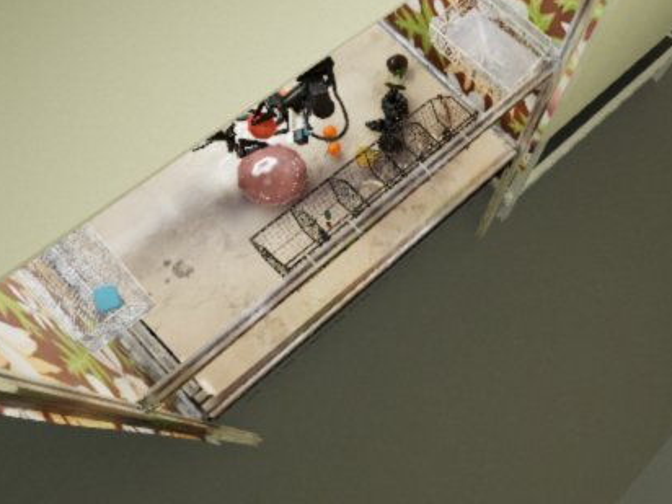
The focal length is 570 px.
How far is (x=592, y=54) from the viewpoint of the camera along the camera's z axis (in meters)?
1.42

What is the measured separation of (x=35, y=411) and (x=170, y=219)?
922 mm

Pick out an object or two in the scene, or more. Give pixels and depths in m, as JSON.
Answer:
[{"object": "pink dish", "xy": [271, 176], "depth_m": 1.701}]

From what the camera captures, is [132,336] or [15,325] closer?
[15,325]

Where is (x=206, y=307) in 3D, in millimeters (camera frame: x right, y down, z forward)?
(-328, 147, 1588)

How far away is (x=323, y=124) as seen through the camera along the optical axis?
1768mm

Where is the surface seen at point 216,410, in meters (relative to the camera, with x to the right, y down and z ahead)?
(-0.292, 0.397, 1.504)

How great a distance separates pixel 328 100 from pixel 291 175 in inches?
12.24

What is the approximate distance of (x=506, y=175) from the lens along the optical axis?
1.90 m

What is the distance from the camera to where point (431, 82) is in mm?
1805

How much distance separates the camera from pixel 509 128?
68.96 inches

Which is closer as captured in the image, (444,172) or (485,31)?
(485,31)

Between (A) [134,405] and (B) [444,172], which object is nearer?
(A) [134,405]

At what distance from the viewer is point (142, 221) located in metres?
1.69

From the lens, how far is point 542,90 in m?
1.46

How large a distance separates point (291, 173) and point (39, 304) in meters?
0.74

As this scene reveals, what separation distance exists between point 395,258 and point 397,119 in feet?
1.36

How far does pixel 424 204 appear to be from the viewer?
1.66m
